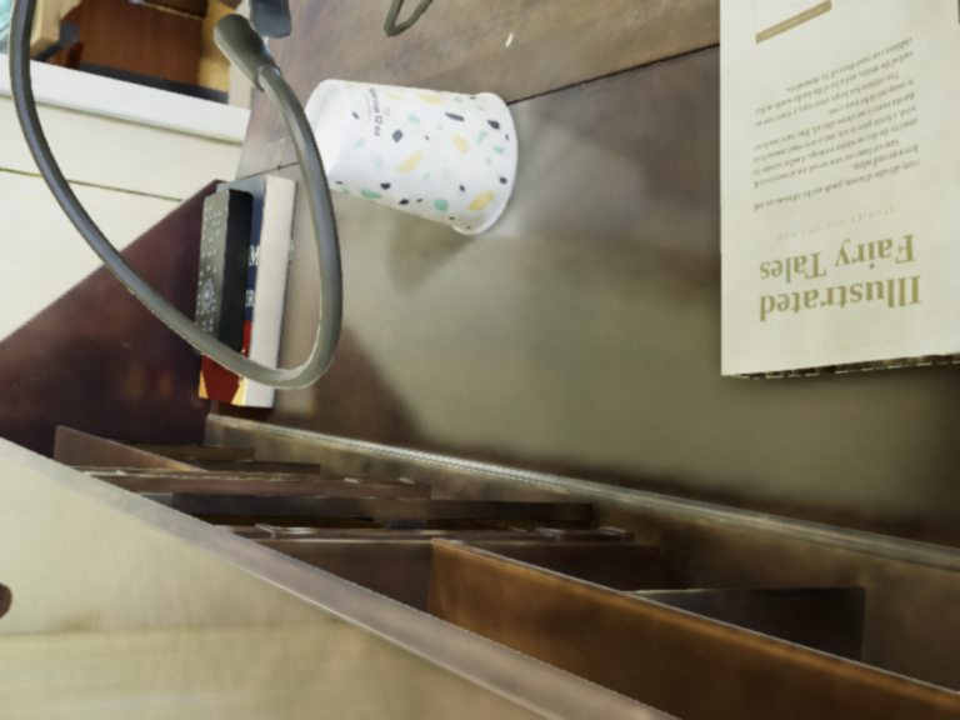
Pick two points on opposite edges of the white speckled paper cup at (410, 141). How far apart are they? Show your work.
Physical size ≈ 7.2 cm
Endpoints: (404, 210), (415, 88)
Size in the image = √((415 − 404)² + (210 − 88)²) = 122 px
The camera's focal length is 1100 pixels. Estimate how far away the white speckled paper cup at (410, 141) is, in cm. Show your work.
Depth = focal length × physical size / size in the image = 1100 × 7.2 / 122 = 64.9 cm
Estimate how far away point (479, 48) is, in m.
0.726
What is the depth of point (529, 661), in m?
0.218
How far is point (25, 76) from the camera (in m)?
0.255
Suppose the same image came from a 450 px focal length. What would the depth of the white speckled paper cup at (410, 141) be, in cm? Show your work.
Depth = focal length × physical size / size in the image = 450 × 7.2 / 122 = 26.6 cm
